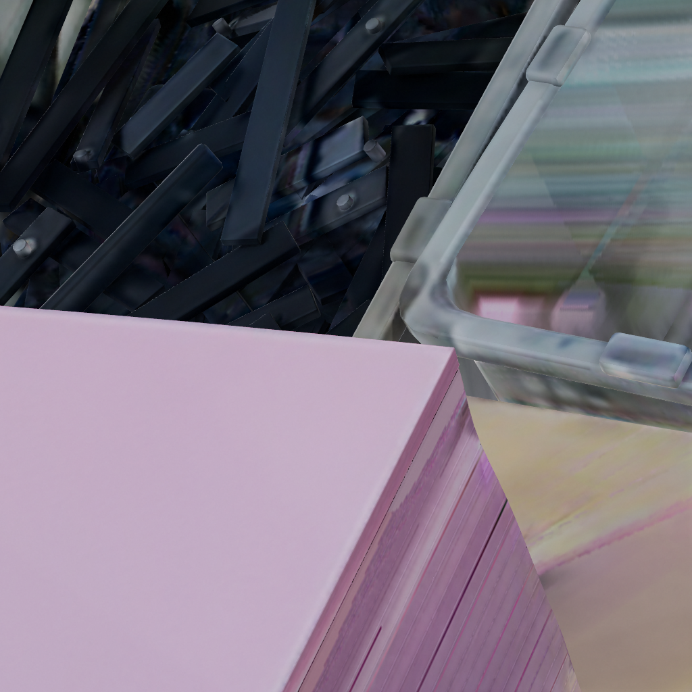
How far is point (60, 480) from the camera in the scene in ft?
2.543

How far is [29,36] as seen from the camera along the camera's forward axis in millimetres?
1398

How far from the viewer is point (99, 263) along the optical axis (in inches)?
49.87

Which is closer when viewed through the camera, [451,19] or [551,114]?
[551,114]

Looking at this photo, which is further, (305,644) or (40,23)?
(40,23)

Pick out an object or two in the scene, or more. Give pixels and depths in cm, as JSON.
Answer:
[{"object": "dark slat", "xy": [248, 220], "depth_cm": 126.0}]

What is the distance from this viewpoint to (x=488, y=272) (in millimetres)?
1128

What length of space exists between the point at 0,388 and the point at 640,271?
482mm

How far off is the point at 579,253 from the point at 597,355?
0.149 m

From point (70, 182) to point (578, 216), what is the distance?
271mm

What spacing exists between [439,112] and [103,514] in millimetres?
625

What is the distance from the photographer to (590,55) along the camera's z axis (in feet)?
3.854

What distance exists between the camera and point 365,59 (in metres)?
1.309

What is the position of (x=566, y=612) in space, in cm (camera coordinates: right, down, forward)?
(7.9, 9.5, 99.6)

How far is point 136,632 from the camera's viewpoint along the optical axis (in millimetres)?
726

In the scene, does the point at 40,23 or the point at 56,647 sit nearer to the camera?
the point at 56,647

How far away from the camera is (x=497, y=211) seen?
1129mm

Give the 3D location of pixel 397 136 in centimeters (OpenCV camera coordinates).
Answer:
(2.4, -9.6, 128.0)
